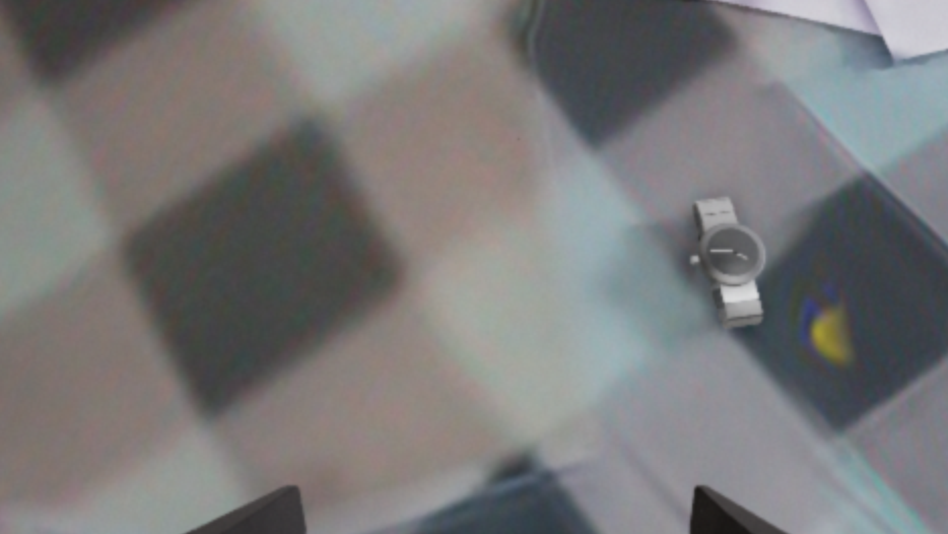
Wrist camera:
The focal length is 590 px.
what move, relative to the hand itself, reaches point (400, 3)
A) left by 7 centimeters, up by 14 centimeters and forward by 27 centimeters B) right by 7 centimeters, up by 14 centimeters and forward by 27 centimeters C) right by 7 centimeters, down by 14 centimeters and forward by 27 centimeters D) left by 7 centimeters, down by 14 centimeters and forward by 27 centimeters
A
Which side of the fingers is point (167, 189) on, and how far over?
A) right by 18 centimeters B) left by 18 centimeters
B
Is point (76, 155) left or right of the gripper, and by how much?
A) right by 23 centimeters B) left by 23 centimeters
B
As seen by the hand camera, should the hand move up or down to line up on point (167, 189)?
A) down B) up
B
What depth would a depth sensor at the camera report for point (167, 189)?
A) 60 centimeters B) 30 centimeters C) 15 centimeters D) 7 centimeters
B
